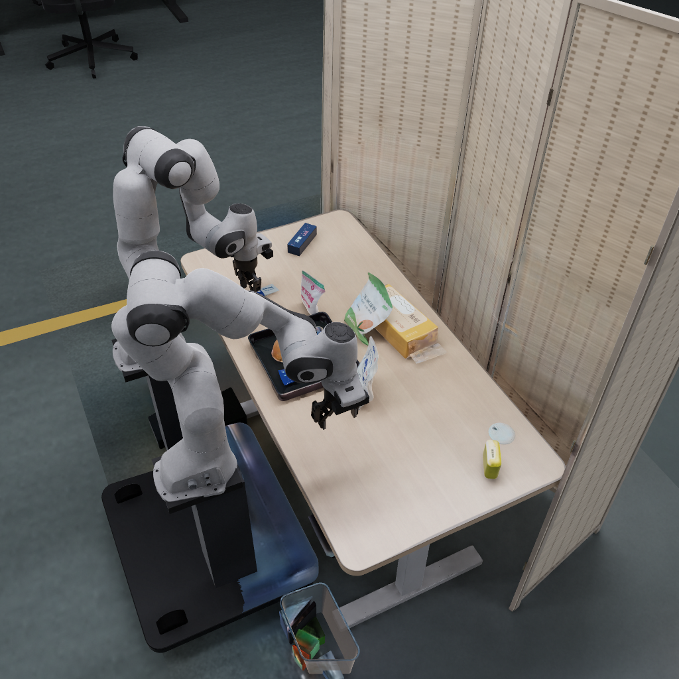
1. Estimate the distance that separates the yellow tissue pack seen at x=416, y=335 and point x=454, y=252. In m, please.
Around 0.63 m
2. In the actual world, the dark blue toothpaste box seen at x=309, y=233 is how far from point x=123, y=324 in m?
Around 1.27 m
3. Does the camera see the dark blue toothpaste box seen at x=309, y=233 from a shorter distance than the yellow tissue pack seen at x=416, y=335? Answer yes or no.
No
